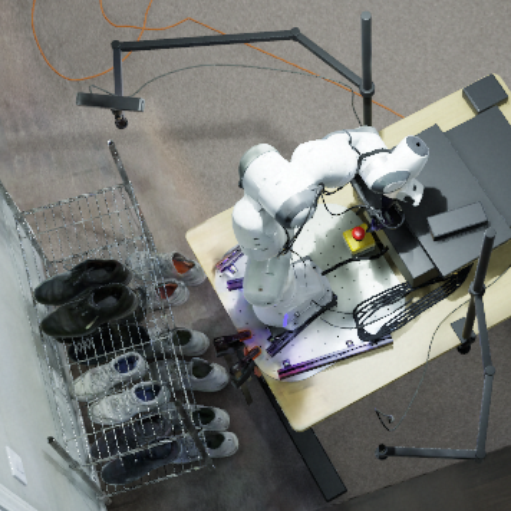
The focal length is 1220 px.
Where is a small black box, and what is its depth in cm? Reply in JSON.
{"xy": [485, 86], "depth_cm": 361.4}
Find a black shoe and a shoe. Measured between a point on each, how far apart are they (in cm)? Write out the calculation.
Black shoe: pixel (115, 297), depth ≈ 395.4 cm
Shoe: pixel (45, 292), depth ≈ 392.3 cm
Difference across the image ≈ 22.1 cm
Depth difference = 395.4 - 392.3 = 3.1 cm
Total distance = √(difference across the image² + depth difference²) = √(22.1² + 3.1²) = 22.3 cm
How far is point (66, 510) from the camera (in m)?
3.63
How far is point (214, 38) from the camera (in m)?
3.27
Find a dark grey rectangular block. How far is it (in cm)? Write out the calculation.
Position in the image: (475, 210)
Edges: (429, 230), (484, 212)
Size in the image = √((484 - 429)² + (230 - 212)²) = 58 px
Actual size ≈ 16.1 cm
Depth = focal length · actual size / size in the image = 1220 · 16.1 / 58 = 338.7 cm
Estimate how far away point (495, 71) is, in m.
4.93
